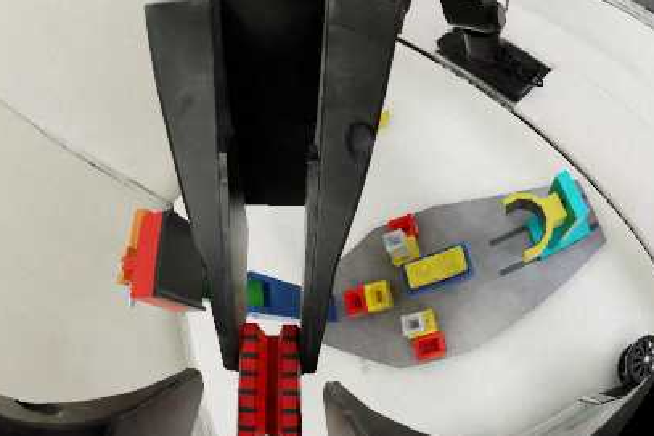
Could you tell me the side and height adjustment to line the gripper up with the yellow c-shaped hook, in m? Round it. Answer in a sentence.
Aiming the tool tip at the yellow c-shaped hook without moving forward requires 0.23 m to the right and 0.02 m up.

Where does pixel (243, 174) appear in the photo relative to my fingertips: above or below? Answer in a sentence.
In the photo, pixel (243, 174) is above the fingertips.

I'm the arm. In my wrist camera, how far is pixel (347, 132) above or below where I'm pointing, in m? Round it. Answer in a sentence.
On the wrist cam picture, pixel (347, 132) is away from where the fingers aim, vertically, by 0.09 m up.

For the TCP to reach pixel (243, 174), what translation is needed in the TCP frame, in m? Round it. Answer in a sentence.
To bring the fingertips to pixel (243, 174), the gripper must move 0.01 m to the left, 0.07 m up and 0.05 m forward.

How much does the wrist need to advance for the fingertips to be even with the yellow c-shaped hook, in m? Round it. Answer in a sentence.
The axial distance from the jaws to the yellow c-shaped hook is 0.09 m.

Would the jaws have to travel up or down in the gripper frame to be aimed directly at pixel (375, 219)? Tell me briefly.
You'd move down.

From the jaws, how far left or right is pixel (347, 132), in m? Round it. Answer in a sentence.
The lateral move that lines the hand up with pixel (347, 132) is 0.03 m to the right.

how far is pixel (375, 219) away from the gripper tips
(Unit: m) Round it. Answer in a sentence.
From the end effector fingertips to pixel (375, 219) it is 0.35 m.

